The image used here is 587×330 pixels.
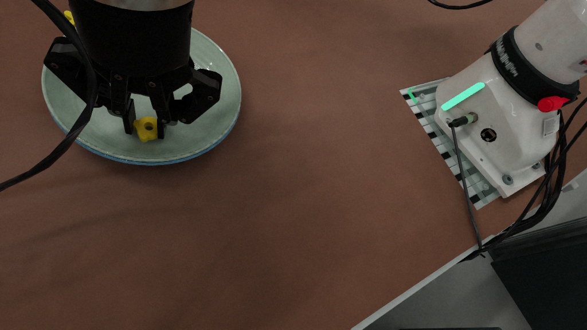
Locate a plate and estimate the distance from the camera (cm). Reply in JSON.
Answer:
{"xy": [85, 146], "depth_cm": 30.0}

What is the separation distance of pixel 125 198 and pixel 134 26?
0.642ft

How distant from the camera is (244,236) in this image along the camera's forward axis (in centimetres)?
35.1

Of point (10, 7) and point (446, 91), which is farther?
point (446, 91)

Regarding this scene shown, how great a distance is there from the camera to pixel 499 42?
18.60 inches

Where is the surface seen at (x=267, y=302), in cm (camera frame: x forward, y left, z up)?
(32.8, 2.7, -14.1)

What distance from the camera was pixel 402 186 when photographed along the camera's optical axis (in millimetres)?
457

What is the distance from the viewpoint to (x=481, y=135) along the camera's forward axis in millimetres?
511

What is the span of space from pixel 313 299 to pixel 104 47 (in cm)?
29.8

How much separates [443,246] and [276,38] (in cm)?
39.4

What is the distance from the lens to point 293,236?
1.212 ft

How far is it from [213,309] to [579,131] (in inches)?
19.98

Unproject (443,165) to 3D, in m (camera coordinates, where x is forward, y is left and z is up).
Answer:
(0.504, -0.236, -0.001)

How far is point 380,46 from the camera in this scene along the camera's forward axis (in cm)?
58.9

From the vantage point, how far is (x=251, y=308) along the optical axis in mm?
321

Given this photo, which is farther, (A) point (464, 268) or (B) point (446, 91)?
(A) point (464, 268)

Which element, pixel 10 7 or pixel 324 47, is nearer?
pixel 10 7

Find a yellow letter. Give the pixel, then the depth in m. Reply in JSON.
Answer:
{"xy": [152, 135], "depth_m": 0.341}

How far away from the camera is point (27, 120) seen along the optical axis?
32.9 cm
